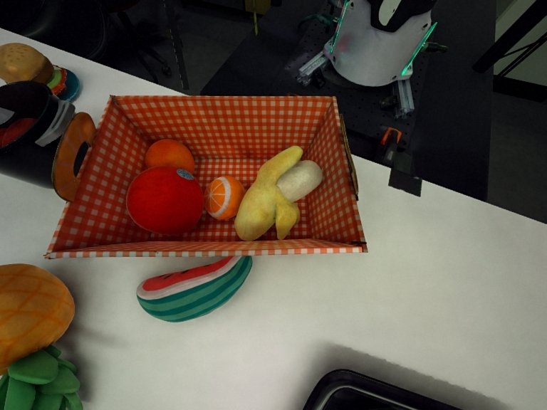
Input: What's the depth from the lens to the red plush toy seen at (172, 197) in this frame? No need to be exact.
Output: 19 centimeters
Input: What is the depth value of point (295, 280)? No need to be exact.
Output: 24 centimeters
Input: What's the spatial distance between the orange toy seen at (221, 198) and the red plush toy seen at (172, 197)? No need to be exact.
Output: 5 centimeters
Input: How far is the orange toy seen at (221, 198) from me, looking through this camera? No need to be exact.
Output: 22 centimeters
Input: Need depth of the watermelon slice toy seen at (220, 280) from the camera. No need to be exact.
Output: 19 centimeters
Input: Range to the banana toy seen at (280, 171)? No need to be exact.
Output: 20 centimeters
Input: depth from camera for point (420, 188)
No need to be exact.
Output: 29 centimeters
